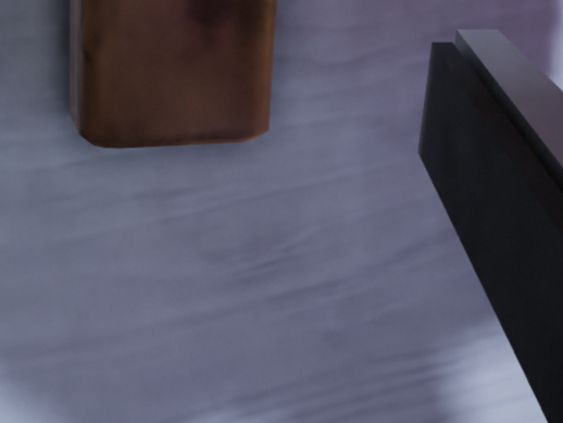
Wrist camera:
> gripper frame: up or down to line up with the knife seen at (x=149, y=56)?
down
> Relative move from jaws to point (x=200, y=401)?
right by 1mm, down by 93mm, forward by 53mm
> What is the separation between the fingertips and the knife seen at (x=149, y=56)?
44mm
